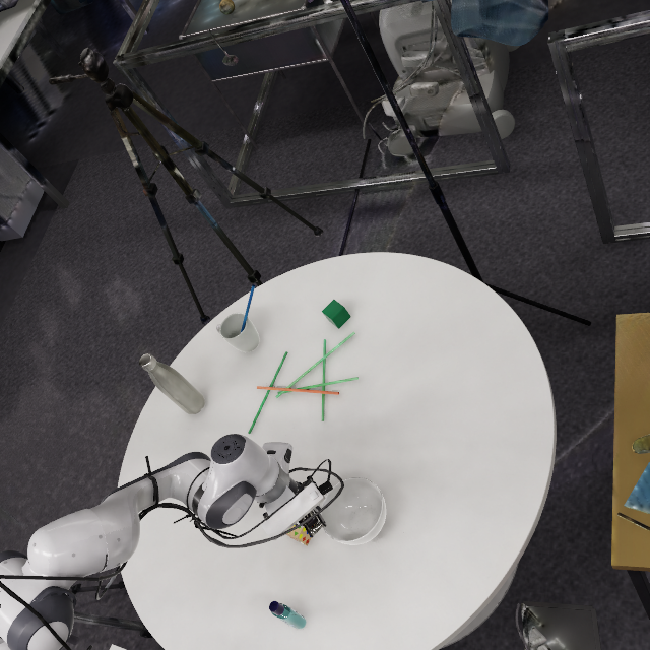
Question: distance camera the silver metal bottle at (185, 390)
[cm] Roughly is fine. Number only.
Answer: 224

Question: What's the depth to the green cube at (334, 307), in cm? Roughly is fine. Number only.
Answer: 225

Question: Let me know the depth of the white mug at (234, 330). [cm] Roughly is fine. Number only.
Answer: 237

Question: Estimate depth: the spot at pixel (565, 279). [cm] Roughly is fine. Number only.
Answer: 294

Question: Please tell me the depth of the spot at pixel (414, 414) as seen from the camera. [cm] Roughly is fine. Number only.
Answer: 202

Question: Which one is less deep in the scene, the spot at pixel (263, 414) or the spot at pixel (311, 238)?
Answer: spot at pixel (263, 414)

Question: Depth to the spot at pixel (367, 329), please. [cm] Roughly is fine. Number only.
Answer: 223

